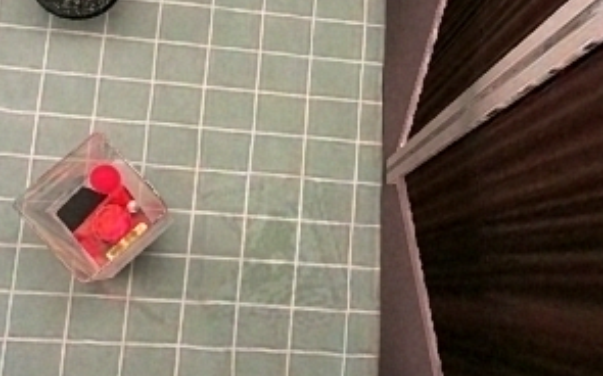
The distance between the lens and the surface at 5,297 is sixty-six centimetres.
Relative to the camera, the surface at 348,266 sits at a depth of sixty-eight centimetres.
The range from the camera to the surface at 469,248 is one hundred two centimetres.
